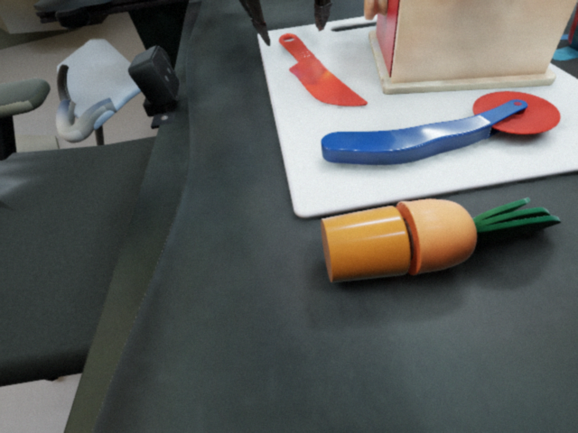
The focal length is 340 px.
Compared with the blue handled utensil near x=387, y=146, the red handled utensil near x=340, y=91 is farther from the lens by 3.2 inches.
A string stretched from the blue handled utensil near x=387, y=146 to the red handled utensil near x=340, y=91 would measure 4.3 inches.
The direct distance between the spot at pixel x=440, y=301 and the spot at pixel x=447, y=205 works out to 2.0 inches.
The segment joining the spot at pixel x=290, y=366 and the spot at pixel x=249, y=8 has a length of 14.2 inches.
